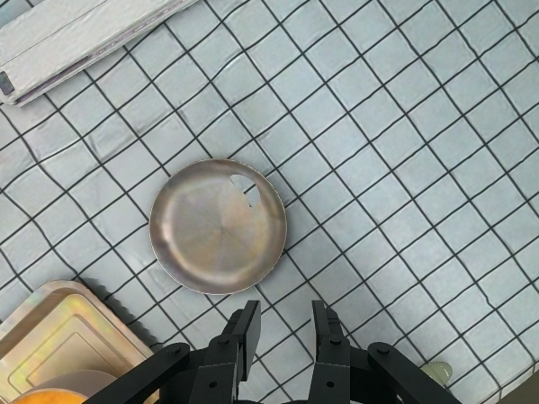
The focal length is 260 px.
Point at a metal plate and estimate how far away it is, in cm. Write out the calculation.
Location: (205, 254)
Endpoints: (148, 226), (286, 226)
Size in the image = 286 - 148 = 138 px
Physical size ≈ 13.9 cm
Distance = focal length · physical size / size in the image = 260 · 13.9 / 138 = 26.2 cm
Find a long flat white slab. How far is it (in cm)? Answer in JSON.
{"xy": [107, 10], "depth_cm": 24.9}
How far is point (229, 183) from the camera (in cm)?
27.3
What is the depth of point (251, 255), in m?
0.276
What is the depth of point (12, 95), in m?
0.254
